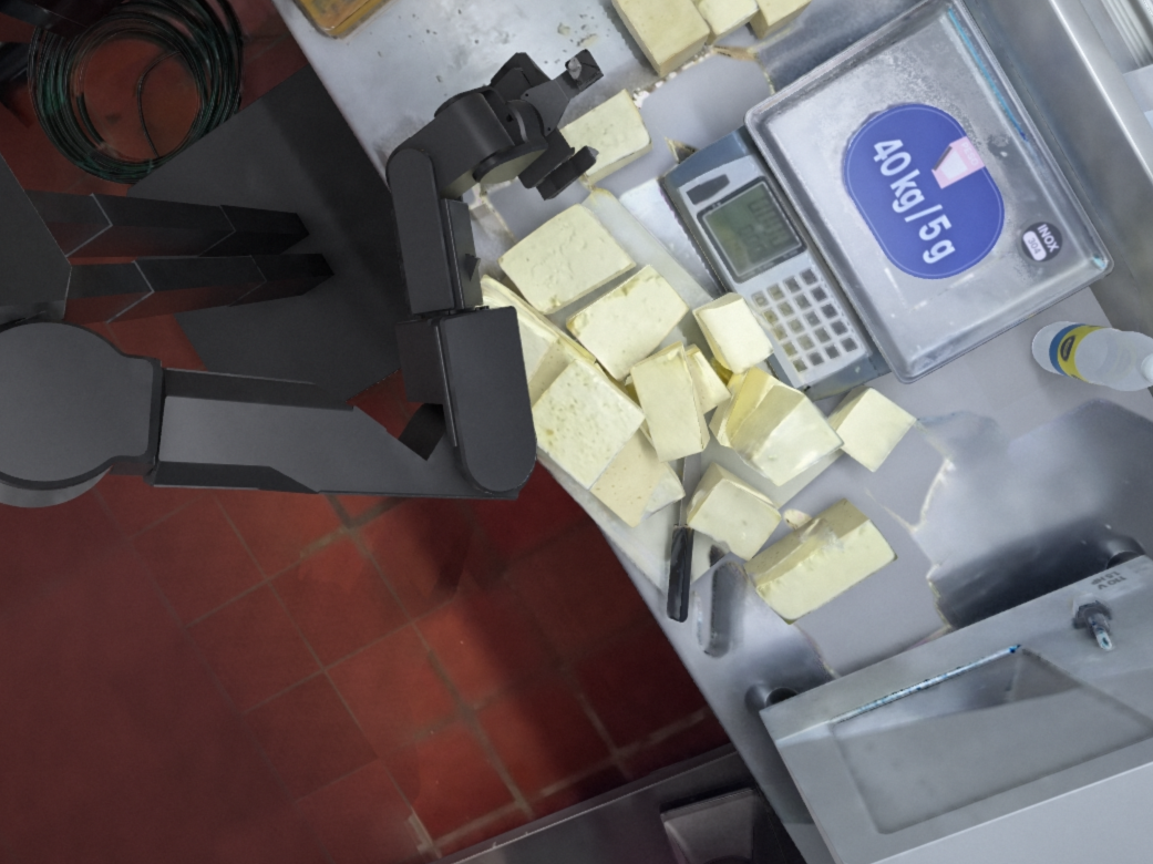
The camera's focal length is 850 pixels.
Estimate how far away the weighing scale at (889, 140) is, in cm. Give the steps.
True size ≈ 34.5 cm
Edges: (846, 48), (1011, 328)
Apparent size = √((1011 − 846)² + (328 − 48)²) = 325 px
Depth = focal length × true size ÷ apparent size = 850 × 34.5 ÷ 325 = 90.2 cm
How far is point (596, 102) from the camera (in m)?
1.04
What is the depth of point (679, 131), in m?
1.04
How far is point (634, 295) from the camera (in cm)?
99.5
